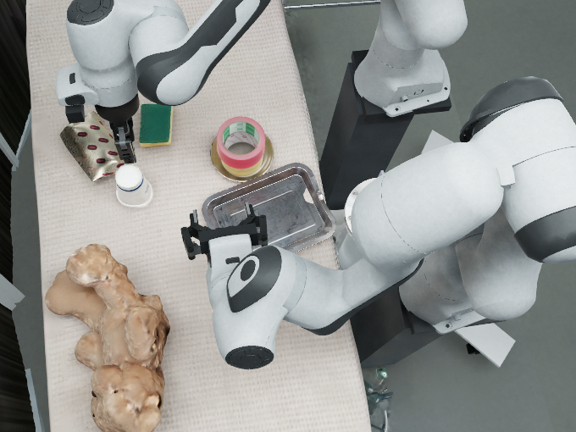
What's the camera's distance to the white cup at pixel (127, 179)? Report lengths in cm.
=> Approx. 135cm
depth of the red tape at pixel (232, 124) relative to the surface at (135, 63), how much more
Report lengths in cm.
=> Approx. 41cm
the depth at the surface at (501, 128)? Report lengths in cm.
=> Approx. 74cm
From this vantage point, how far off is the plate at pixel (218, 161)? Report lengths in cm.
=> Approx. 146cm
I'd like the distance from the camera to the surface at (456, 30). Report lengths in cm.
=> Approx. 118cm
